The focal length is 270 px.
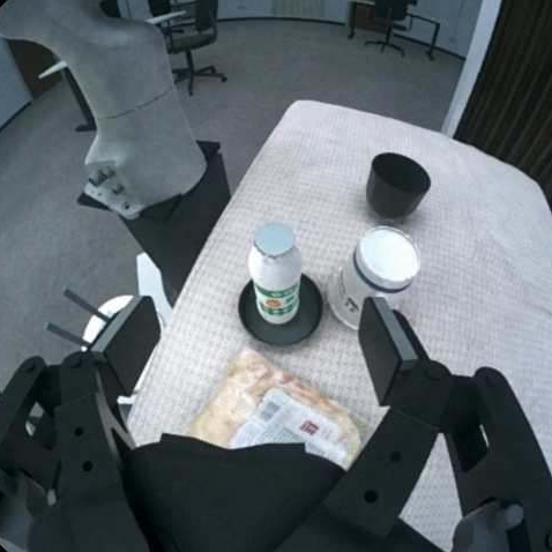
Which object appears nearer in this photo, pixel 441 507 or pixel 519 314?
pixel 441 507

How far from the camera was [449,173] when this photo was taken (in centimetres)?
37.4

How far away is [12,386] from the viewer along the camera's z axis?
1.89 inches

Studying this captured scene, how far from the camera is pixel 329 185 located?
35.3 centimetres

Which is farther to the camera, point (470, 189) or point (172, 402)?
point (470, 189)

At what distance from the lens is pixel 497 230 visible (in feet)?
1.045

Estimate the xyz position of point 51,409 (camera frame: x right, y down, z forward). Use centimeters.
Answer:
(-7.4, 4.3, 5.9)

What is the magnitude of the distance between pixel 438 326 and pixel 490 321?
85 mm

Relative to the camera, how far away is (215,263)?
29.7 centimetres

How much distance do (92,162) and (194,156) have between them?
0.154 metres

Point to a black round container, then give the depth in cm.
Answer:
(393, 184), 32.9 cm

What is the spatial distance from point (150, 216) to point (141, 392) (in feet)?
0.725

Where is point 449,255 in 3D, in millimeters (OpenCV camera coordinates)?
(224, -26, 296)

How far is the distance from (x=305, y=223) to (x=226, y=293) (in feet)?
0.421

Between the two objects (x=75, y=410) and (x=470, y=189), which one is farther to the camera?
(x=470, y=189)

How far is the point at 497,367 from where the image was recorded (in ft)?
0.742

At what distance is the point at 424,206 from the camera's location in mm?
336

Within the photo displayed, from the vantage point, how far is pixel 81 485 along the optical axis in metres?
0.028
